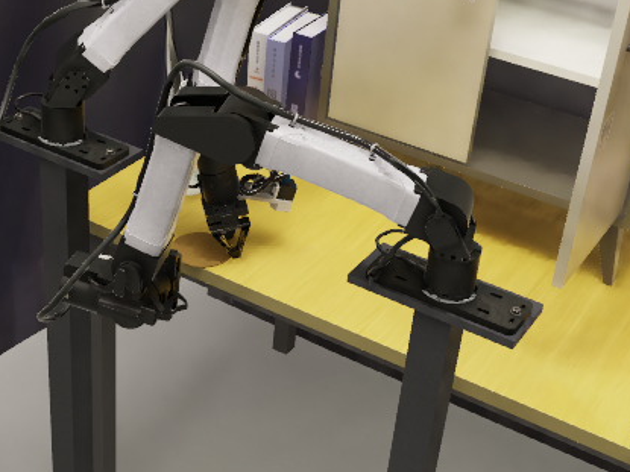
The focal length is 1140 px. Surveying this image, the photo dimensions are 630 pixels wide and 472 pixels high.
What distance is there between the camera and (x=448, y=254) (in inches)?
52.89

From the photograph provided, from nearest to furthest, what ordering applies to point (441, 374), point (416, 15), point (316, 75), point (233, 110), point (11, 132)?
point (233, 110), point (441, 374), point (11, 132), point (416, 15), point (316, 75)

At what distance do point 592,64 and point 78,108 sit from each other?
0.765m

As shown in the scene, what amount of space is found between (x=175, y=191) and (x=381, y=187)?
26.0cm

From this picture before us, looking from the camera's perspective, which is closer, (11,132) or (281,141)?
(281,141)

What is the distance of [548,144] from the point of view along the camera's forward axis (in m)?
1.937

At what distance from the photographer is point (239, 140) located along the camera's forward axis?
4.348ft

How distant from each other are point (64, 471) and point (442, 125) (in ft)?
2.903

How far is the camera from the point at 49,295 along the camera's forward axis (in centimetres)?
180.4

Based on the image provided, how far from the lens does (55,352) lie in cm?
186.0

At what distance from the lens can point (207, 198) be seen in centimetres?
174.2

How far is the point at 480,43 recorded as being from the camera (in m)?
1.742

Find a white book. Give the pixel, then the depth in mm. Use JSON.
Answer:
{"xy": [252, 81], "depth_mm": 1990}

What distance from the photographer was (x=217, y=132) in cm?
132.6

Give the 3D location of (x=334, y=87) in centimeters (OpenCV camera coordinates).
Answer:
(3.3, -24.9, 191.4)

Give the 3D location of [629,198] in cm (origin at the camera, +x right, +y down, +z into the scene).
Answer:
(48.7, -5.9, 180.4)

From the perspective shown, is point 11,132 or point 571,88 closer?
point 11,132

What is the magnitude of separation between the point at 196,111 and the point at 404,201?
0.264m
